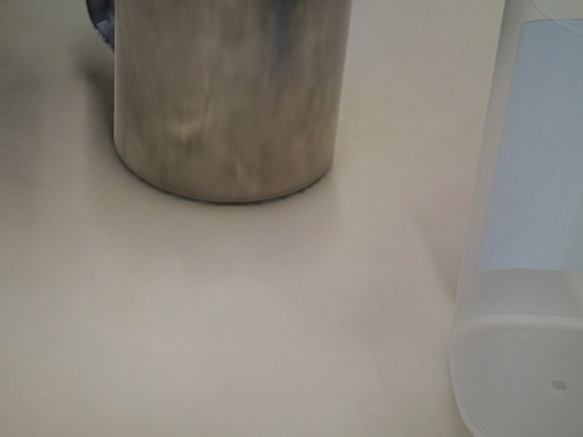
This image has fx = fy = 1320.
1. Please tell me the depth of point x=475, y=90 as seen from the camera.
about 51.7 cm
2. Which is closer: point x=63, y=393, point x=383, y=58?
point x=63, y=393
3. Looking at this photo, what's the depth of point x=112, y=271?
about 40.5 cm
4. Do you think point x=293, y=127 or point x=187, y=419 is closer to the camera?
point x=187, y=419
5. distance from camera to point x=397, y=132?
about 48.6 cm
